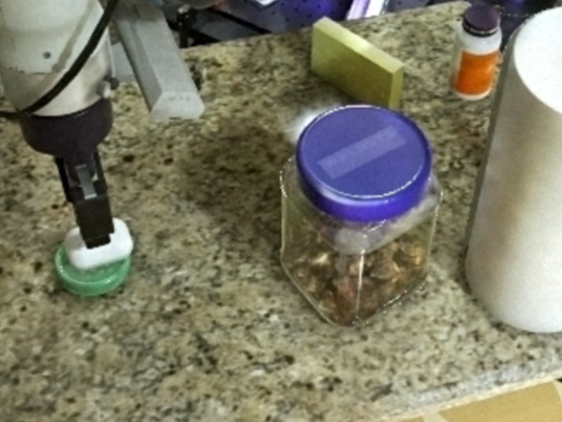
### Give the depth of the closed jar located at <325, 263> relative to the camera. Reply in plain English.
Estimated at 0.910 m.

### how far away is the pale yellow sponge located at <379, 87> from the camera in this shot
Reply in plain English.
I'd estimate 1.117 m.

### Is the surface at <153, 256> in excess of 2 m from the lens?
no

### Can you tell me whether the surface at <403, 403> or the surface at <6, 139> is closer to the camera? Reply in plain English.
I'd say the surface at <403, 403>.

### Relative to the camera, is the surface at <11, 151> nearer than the surface at <379, 410>?
no

